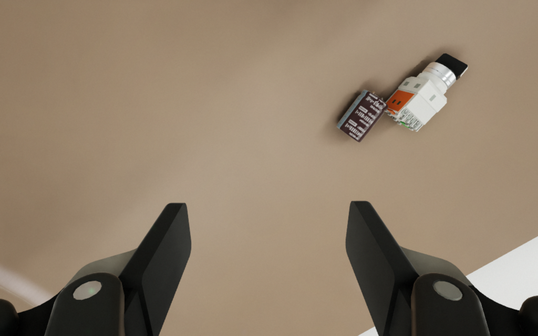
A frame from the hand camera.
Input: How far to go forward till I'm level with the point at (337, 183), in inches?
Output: About 7.8 inches along the axis.
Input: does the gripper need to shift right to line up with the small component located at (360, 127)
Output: yes
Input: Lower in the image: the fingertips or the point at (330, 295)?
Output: The point at (330, 295) is lower in the image.
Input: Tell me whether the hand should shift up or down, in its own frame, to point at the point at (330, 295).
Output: In the gripper frame, the vertical direction toward the point at (330, 295) is down.
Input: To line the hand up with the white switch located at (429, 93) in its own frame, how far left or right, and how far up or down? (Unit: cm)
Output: You'd move 14.5 centimetres to the right and 2.4 centimetres up.
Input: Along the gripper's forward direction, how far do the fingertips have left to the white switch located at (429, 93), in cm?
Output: Still 16.8 centimetres.
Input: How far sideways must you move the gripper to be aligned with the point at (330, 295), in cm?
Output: Around 8.2 centimetres to the right.
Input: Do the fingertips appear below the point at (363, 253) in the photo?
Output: No.
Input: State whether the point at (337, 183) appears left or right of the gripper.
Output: Right, judging by the image.
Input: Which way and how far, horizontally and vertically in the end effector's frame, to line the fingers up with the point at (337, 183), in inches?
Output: To line the gripper up with the point at (337, 183) in its own frame, it should move 3.1 inches to the right and 3.2 inches down.
